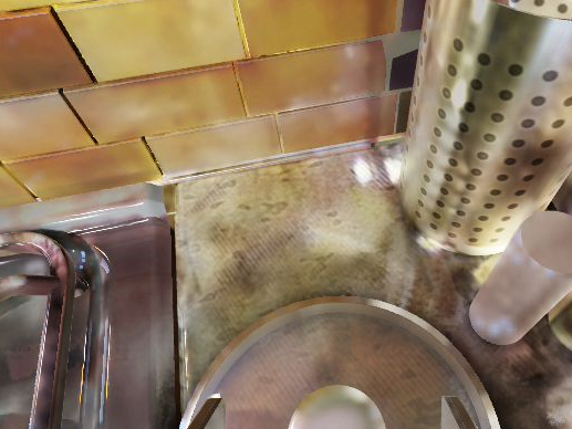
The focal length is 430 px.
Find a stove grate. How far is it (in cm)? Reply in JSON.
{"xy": [65, 283], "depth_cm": 27.5}
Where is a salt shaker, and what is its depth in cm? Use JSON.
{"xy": [499, 310], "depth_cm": 24.3}
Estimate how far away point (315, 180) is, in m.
0.354
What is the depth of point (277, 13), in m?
0.261
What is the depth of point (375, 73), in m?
0.318
